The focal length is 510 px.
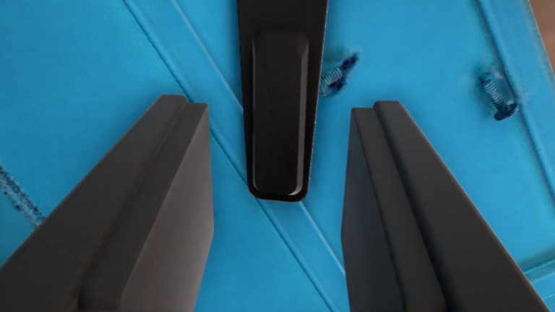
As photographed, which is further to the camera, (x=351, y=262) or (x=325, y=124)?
(x=325, y=124)

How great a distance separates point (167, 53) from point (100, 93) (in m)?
0.015

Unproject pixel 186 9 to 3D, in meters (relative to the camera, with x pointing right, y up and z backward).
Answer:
(-0.014, 0.023, -0.081)

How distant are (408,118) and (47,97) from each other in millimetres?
60

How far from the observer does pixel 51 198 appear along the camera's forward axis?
95mm

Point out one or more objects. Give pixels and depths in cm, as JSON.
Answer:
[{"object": "screw", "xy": [504, 105], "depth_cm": 8.4}, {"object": "black tapered bar", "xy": [286, 61], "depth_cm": 7.7}]

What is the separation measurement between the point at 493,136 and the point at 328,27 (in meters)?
0.035

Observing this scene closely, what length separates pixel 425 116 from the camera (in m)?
0.089

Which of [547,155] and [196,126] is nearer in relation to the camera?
[196,126]

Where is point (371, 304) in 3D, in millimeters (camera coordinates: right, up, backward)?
(9, -14, -50)

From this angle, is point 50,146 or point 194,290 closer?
point 194,290

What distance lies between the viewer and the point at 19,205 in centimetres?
9.6

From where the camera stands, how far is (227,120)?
8.6 centimetres

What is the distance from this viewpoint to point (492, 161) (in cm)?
9.3

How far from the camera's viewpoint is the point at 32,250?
40mm

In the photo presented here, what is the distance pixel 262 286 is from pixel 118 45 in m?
0.054

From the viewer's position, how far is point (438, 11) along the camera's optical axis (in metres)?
0.081

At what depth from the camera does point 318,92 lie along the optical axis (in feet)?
0.265
